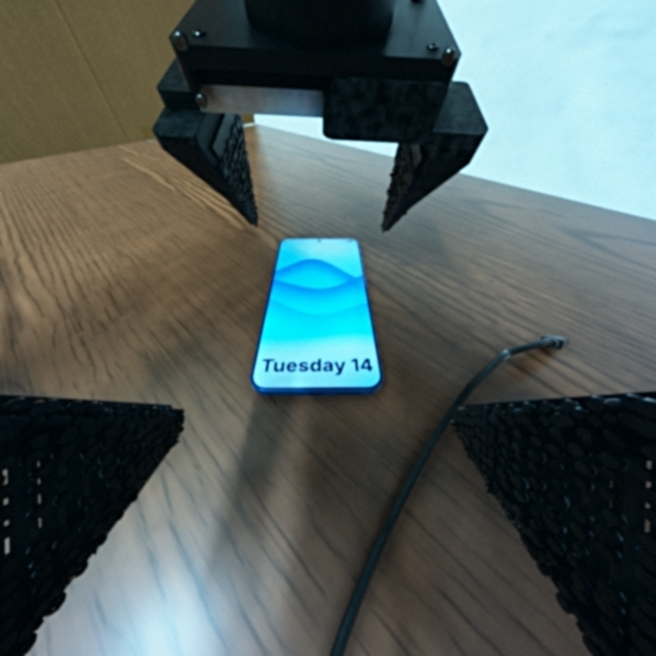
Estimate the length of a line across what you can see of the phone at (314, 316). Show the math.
Physical size ≈ 7.5 cm
Edges: (263, 317), (372, 316)
Apparent size = √((372 - 263)² + (317 - 316)²) = 109 px
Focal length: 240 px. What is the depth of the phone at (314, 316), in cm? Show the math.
Depth = focal length × physical size / apparent size = 240 × 7.5 / 109 = 16.5 cm
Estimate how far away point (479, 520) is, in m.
0.10
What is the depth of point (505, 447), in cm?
6.2
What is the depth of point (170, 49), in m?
0.47
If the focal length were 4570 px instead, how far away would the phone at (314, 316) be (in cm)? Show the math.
Depth = focal length × physical size / apparent size = 4570 × 7.5 / 109 = 314.4 cm
